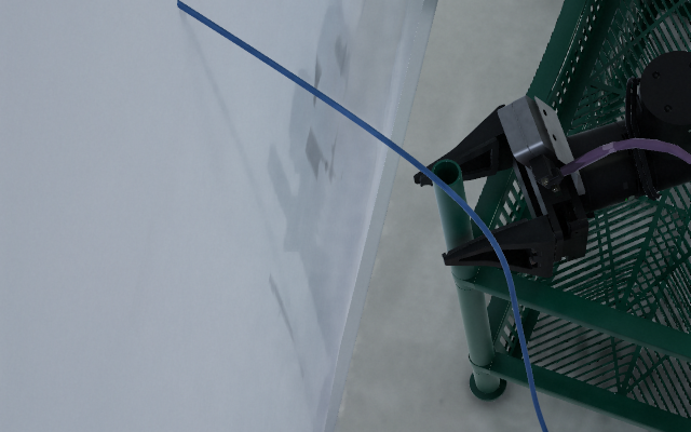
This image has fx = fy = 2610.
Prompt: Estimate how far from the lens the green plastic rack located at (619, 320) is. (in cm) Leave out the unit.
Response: 191

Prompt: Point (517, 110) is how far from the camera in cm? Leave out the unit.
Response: 179

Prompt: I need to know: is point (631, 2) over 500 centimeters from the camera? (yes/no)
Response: no

